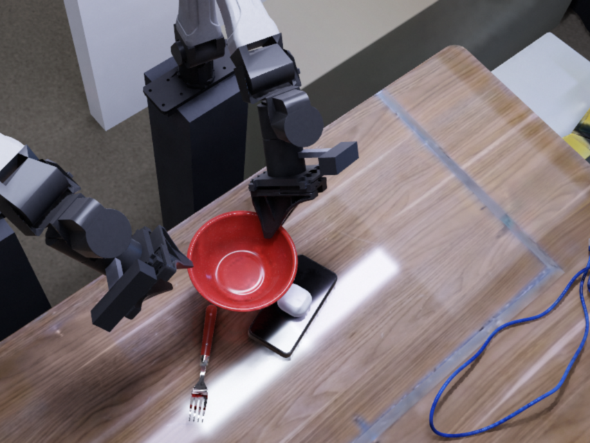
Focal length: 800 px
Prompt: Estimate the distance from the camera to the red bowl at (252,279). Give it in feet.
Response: 4.0ft.

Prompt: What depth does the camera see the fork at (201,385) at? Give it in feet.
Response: 4.1ft.

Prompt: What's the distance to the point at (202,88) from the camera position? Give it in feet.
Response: 4.9ft.

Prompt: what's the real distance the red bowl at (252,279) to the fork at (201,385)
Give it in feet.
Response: 0.6ft.

